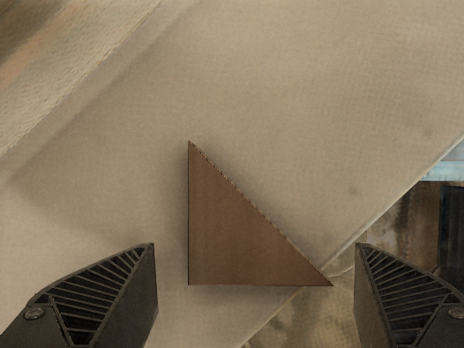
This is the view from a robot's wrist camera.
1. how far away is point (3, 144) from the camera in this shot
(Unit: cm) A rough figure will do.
20 cm
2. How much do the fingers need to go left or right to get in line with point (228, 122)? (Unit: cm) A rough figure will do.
Left by 1 cm
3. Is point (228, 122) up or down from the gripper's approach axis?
Up
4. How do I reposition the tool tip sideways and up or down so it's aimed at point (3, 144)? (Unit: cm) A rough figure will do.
Left by 9 cm, up by 4 cm
